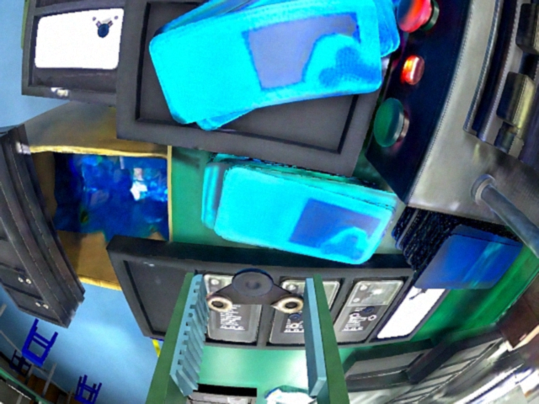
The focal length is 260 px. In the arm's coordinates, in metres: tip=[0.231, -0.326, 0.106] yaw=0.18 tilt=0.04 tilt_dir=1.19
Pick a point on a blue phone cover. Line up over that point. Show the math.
Blue phone cover: pixel (199, 15)
Going straight down, the gripper lands at: (257, 179)
Offset right in the image ≈ -0.039 m
Offset up in the image ≈ 0.127 m
Image right, in the arm's axes = (cos(yaw), sin(yaw)) = (cos(0.18), sin(0.18)) = (0.984, 0.179)
Image up, in the arm's axes = (-sin(yaw), cos(yaw)) = (-0.179, 0.984)
Move = offset right · image right + offset up · image up = -0.039 · (0.984, 0.179) + 0.127 · (-0.179, 0.984) = (-0.061, 0.118) m
New position = tip + move = (0.231, -0.326) + (-0.061, 0.118) = (0.170, -0.208) m
Distance to move = √((-0.061)² + 0.118²) = 0.133 m
Already lined up (within 0.02 m)? 0.133 ≥ 0.02, so no
